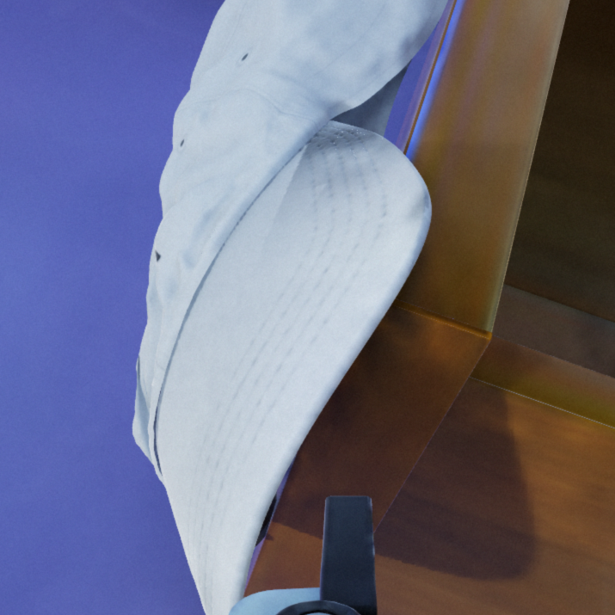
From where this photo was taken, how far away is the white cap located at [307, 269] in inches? 9.3
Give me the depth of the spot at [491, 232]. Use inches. 10.1
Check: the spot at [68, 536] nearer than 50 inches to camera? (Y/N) Y
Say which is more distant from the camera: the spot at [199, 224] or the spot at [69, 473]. spot at [69, 473]
